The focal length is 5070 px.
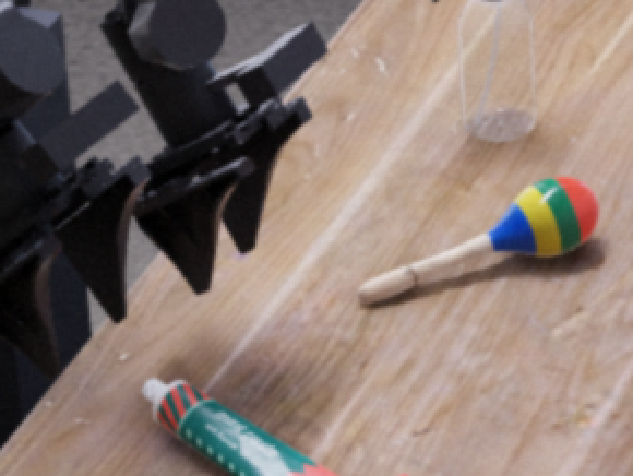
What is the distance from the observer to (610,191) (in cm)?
389.7

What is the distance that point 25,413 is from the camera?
4.244 m

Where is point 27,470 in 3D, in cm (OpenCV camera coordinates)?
(-20.7, 16.6, 362.4)

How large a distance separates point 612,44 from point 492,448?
1.862ft

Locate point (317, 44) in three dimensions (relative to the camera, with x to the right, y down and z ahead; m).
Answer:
(0.001, -0.138, 3.634)

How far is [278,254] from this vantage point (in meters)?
3.847

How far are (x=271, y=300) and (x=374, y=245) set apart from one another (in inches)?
4.09

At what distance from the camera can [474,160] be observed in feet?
12.942

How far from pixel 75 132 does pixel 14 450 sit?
371 millimetres

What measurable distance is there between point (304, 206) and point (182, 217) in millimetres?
277

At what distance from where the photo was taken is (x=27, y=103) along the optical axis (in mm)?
3374

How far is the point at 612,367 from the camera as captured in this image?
3.695 m

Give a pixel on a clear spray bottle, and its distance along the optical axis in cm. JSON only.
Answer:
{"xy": [492, 108], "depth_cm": 394.2}

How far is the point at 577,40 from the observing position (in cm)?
409.0

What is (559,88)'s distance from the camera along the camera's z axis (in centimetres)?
402.9

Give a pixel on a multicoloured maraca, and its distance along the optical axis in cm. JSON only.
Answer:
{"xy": [559, 221], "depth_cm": 378.9}
